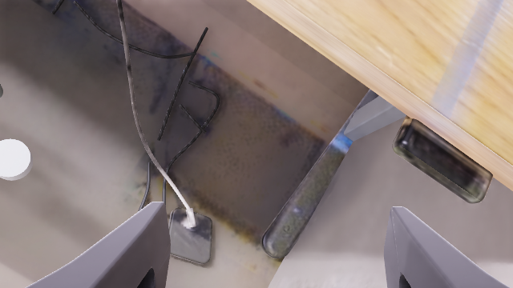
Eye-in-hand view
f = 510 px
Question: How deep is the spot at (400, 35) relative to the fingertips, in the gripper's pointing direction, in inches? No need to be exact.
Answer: Around 11 in to go.

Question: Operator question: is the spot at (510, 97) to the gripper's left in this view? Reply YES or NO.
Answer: NO

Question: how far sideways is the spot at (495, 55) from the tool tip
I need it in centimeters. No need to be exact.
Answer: It comes to 17 cm right.

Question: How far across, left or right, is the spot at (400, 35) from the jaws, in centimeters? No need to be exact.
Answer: Something like 9 cm right.

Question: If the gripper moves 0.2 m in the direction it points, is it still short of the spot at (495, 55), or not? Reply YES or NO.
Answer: YES

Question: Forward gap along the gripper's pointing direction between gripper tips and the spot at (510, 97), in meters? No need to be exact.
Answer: Approximately 0.28 m.

